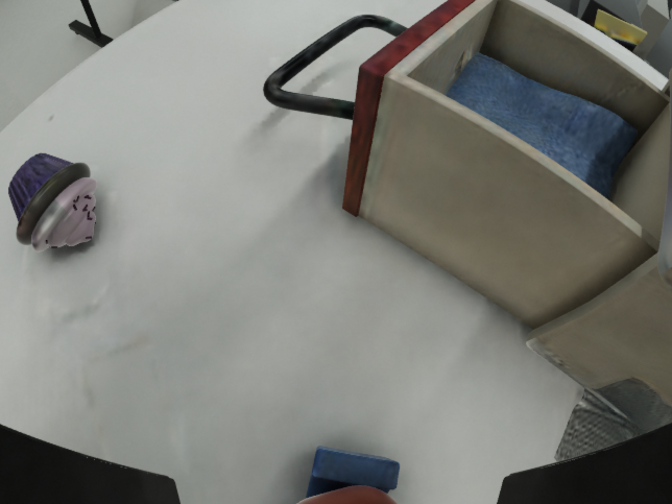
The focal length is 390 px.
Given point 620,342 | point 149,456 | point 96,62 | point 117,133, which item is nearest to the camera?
point 620,342

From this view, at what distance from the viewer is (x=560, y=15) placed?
331 mm

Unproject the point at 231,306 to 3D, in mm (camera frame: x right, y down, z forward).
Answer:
(-48, 25, 173)

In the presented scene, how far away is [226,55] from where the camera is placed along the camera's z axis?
25.5 cm

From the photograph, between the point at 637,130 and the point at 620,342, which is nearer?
the point at 620,342

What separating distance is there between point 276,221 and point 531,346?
13.9cm

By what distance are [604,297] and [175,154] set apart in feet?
0.73

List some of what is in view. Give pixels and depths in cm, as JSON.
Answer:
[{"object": "drawer", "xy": [549, 240], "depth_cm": 12.7}, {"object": "cupcake", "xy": [42, 194], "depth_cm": 14.3}]

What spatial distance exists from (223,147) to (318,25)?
144 millimetres

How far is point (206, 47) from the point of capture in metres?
0.26

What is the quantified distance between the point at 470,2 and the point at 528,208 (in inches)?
4.07

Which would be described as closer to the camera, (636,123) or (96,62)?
(636,123)

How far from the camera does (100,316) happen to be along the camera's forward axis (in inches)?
6.57

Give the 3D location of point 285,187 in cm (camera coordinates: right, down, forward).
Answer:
(-2.7, -3.4, 20.4)

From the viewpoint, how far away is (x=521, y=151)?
0.11 meters

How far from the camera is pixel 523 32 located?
167mm

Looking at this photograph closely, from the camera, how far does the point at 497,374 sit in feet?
0.54

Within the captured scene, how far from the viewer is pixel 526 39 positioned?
0.552 ft
